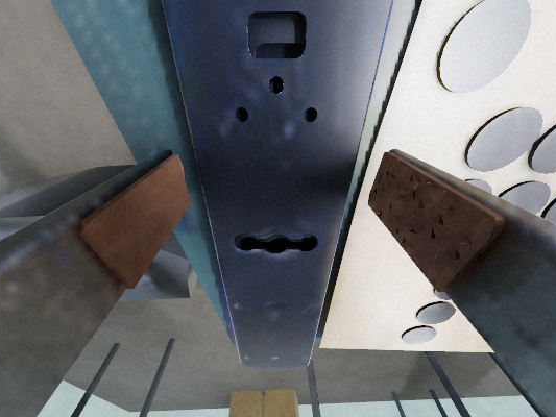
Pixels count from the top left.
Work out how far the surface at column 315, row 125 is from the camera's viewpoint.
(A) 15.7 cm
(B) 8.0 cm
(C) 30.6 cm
(B) 8.0 cm
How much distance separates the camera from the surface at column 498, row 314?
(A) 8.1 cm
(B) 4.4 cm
(B) 4.4 cm
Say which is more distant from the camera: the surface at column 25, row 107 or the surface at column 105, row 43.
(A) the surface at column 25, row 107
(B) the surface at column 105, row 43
(A) the surface at column 25, row 107
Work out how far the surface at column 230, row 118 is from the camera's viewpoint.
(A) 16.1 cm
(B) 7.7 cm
(B) 7.7 cm
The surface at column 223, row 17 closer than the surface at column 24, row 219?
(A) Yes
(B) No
(A) Yes
